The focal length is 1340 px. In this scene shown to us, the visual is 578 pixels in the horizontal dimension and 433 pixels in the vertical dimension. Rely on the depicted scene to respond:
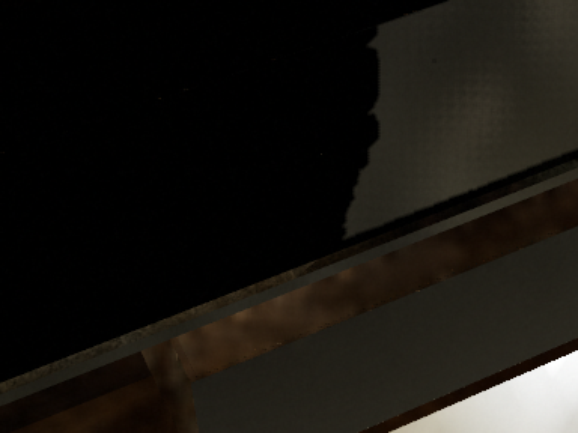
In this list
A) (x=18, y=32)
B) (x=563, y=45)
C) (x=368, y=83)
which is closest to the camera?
(x=18, y=32)

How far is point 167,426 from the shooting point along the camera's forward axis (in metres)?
3.340

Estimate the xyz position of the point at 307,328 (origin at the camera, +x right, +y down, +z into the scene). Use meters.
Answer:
(0.039, 0.232, 2.768)

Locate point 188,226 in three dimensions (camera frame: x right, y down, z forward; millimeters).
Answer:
(-175, 17, 2336)

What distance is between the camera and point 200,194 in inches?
89.94

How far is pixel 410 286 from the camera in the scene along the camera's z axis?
111.29 inches

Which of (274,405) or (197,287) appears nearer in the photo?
(197,287)

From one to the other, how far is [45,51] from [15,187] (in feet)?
0.898

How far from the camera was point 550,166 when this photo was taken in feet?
8.892

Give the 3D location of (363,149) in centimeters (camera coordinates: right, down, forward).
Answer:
(13.3, -12.0, 239.1)

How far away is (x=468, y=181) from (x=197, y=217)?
59.3cm

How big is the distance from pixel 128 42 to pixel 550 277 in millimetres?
1427

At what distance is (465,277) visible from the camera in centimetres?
286.6

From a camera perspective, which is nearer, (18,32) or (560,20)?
(18,32)

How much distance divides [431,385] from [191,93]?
134.2 centimetres

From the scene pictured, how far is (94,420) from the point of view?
3.356m

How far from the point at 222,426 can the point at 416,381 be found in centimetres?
51.2

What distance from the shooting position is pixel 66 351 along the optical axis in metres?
2.455

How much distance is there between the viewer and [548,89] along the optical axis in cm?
250.4

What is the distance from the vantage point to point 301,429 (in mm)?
3059

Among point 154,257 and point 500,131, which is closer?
point 154,257

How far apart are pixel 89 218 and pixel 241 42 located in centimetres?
40.4

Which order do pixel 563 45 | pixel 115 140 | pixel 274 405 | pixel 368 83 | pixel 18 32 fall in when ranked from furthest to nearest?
pixel 274 405 → pixel 563 45 → pixel 368 83 → pixel 115 140 → pixel 18 32
